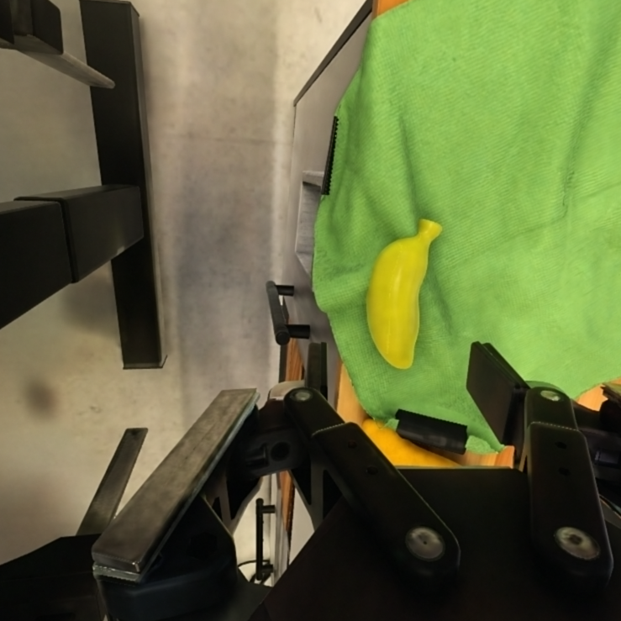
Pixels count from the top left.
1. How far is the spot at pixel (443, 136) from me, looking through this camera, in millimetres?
242 millimetres, roughly.
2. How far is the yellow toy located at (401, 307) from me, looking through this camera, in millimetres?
238 millimetres, roughly.
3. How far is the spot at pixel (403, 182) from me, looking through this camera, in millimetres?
236 millimetres, roughly.
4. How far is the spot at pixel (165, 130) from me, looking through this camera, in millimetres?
735 millimetres, roughly.
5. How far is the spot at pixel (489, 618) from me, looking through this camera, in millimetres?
64 millimetres, roughly.
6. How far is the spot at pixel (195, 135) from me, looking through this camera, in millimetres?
745 millimetres, roughly.
